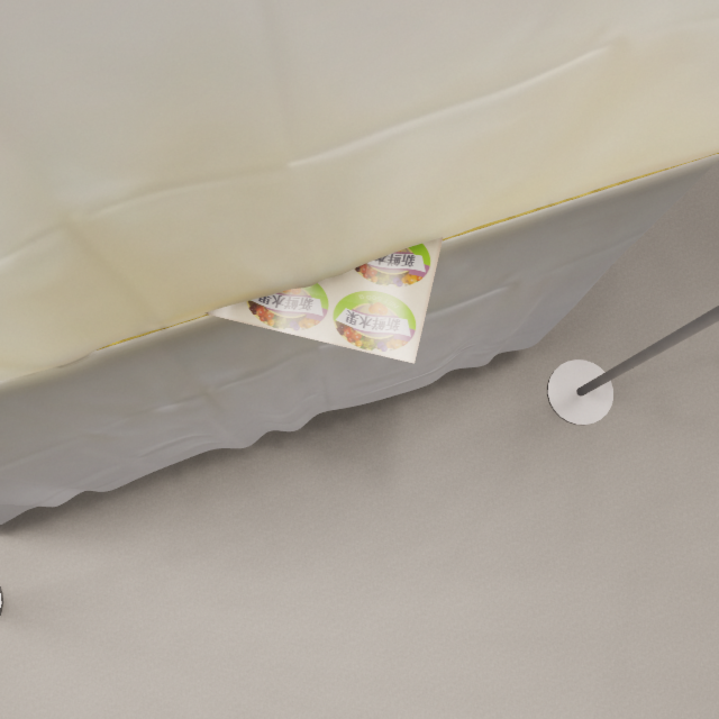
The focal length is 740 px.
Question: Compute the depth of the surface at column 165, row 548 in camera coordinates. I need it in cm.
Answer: 127 cm

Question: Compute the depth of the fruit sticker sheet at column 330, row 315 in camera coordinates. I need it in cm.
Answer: 60 cm

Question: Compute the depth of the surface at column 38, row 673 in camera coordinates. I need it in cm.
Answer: 122 cm

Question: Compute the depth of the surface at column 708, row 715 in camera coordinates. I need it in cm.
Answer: 123 cm

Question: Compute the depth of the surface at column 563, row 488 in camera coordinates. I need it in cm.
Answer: 130 cm

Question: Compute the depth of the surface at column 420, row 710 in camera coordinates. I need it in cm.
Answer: 122 cm

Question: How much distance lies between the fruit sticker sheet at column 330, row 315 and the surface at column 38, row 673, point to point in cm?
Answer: 97 cm

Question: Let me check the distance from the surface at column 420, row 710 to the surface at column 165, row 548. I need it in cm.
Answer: 50 cm

